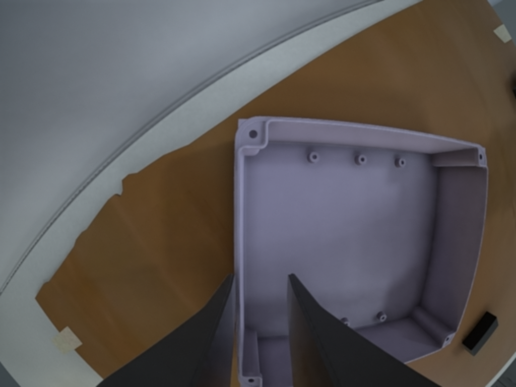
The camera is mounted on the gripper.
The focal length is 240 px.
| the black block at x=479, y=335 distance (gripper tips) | 28.8 cm. |
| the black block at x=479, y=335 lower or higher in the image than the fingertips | Lower. |
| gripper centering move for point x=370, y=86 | 7.8 cm right / 11.0 cm up. |
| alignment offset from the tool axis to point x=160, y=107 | 6.1 cm left / 8.9 cm up. |
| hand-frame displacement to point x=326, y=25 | 5.0 cm right / 15.9 cm up / 6.3 cm forward. |
